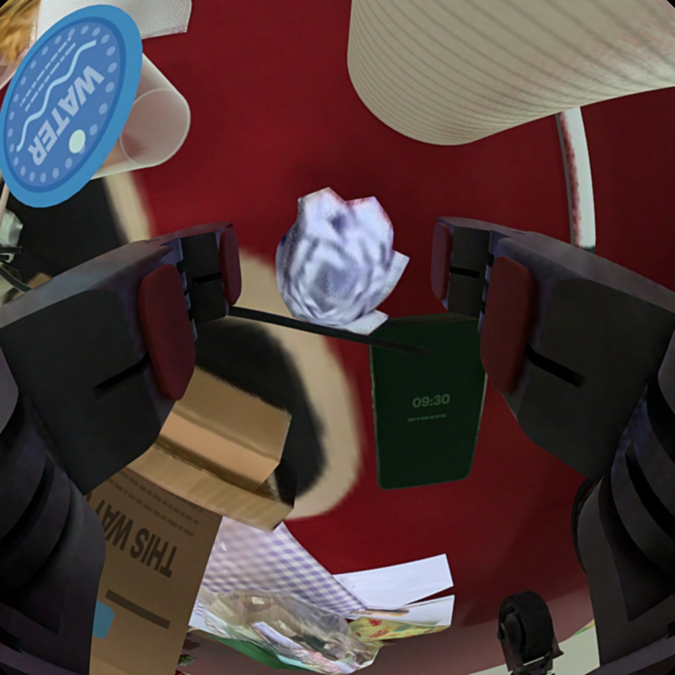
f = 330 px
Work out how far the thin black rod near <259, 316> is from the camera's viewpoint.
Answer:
0.146 meters
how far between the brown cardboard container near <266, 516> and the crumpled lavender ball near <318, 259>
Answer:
0.179 meters
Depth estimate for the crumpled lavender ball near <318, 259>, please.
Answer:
0.152 meters
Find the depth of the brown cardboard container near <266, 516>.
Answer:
0.205 meters
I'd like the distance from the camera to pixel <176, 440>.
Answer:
0.174 meters
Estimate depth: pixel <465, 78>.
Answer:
0.063 meters
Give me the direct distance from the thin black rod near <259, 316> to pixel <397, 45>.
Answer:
0.122 meters
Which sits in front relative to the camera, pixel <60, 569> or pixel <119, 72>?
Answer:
pixel <60, 569>
